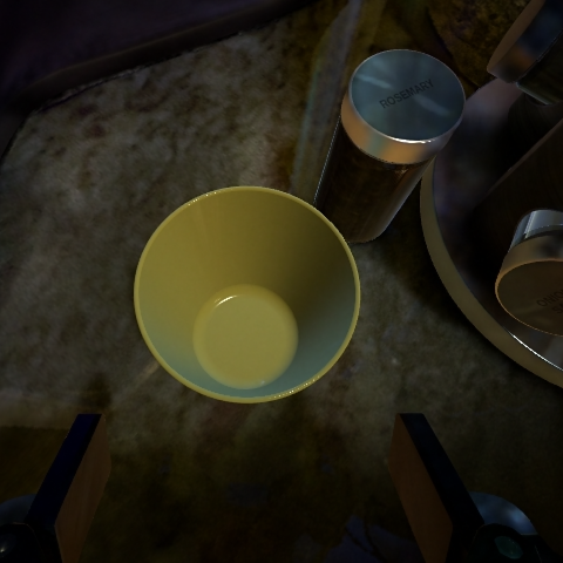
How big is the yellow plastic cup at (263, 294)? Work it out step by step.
Real span ≈ 7.6 cm
Endpoints: (133, 294), (360, 294)
Span in pixels = 360 − 133 = 227 px
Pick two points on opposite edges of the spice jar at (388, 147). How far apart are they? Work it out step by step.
Real span ≈ 4.3 cm
Endpoints: (340, 113), (424, 173)
Span in pixels = √((424 − 340)² + (173 − 113)²) = 103 px
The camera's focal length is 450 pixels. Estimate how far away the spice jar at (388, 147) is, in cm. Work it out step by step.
Depth = focal length × real span ÷ span in pixels = 450 × 4.3 ÷ 103 = 18.8 cm
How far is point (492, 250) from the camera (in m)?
0.21
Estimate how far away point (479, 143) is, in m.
0.24
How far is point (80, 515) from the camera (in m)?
0.11
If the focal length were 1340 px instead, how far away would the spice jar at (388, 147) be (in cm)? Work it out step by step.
Depth = focal length × real span ÷ span in pixels = 1340 × 4.3 ÷ 103 = 55.9 cm
